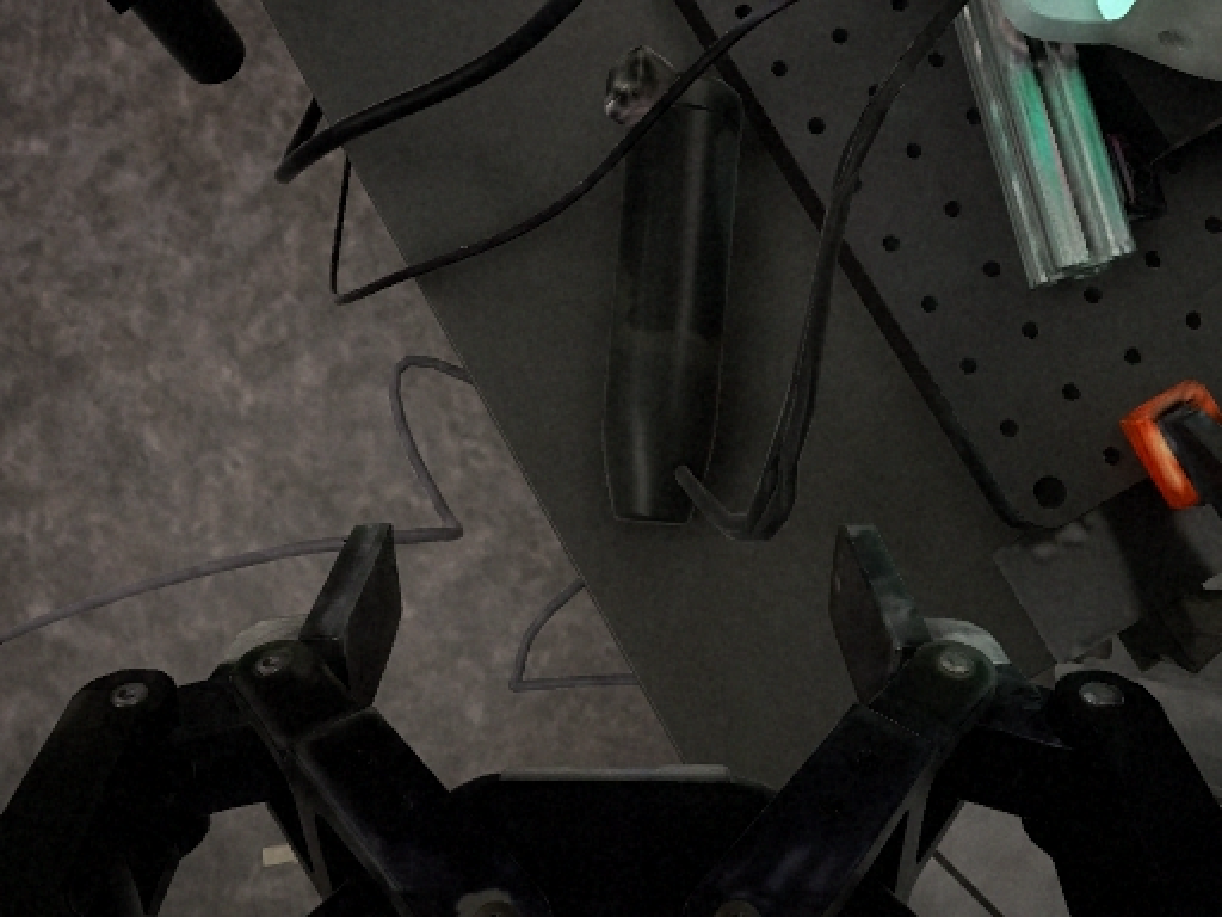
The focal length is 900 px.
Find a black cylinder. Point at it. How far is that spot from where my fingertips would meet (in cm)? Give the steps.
Where the fingertips would meet: pixel (613, 532), depth ≈ 18.8 cm
Black cylinder: pixel (652, 431), depth ≈ 28.6 cm
Ahead = object depth - fingertip depth = 28.6 - 18.8 = 9.8 cm
Right of the fingertips ≈ 1.3 cm
Down from the fingertips ≈ -2.4 cm
Total distance = sqrt(ahead^2 + right^2 + down^2) = sqrt(9.8^2 + 1.3^2 + (-2.4)^2) = 10.2 cm
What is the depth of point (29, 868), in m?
0.099
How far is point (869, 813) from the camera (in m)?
0.101
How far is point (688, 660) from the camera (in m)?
0.314
